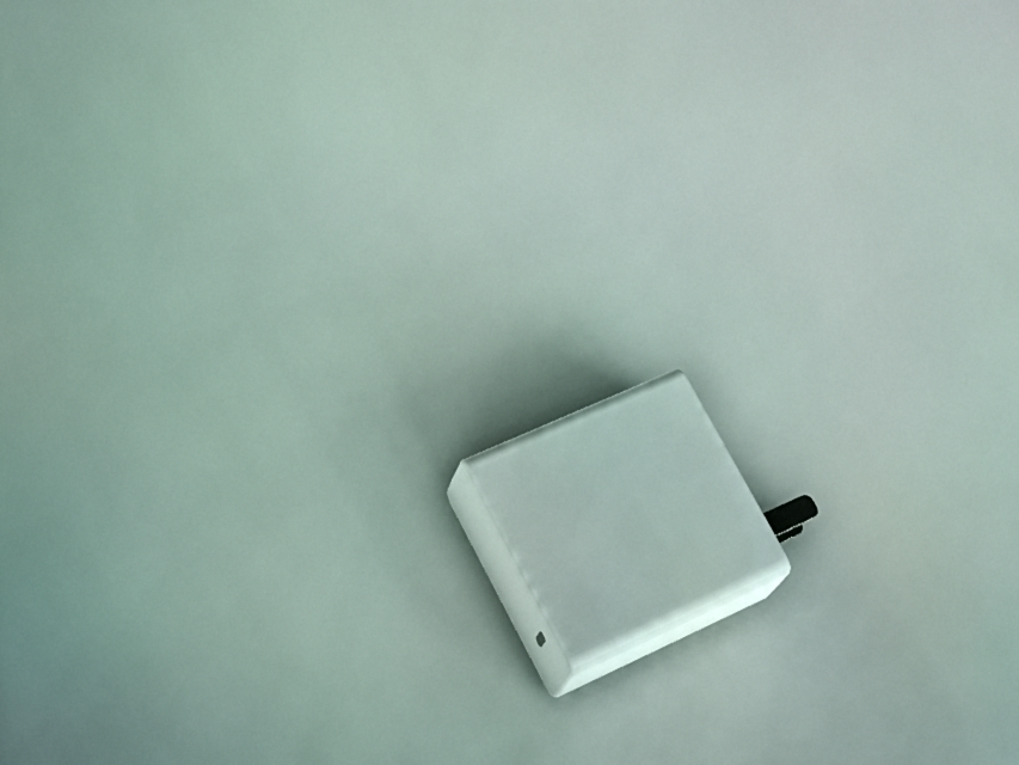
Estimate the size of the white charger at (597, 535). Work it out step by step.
Actual size ≈ 6.6 cm
Endpoints: (493, 586), (738, 469)
Size in pixels = √((738 - 493)² + (586 - 469)²) = 272 px
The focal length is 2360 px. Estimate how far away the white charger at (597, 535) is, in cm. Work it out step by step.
Depth = focal length × actual size / size in pixels = 2360 × 6.6 / 272 = 57.3 cm
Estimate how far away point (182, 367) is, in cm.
58.2
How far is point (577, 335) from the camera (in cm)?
61.0
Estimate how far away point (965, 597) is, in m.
0.61
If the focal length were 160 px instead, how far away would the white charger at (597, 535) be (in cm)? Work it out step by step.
Depth = focal length × actual size / size in pixels = 160 × 6.6 / 272 = 3.9 cm
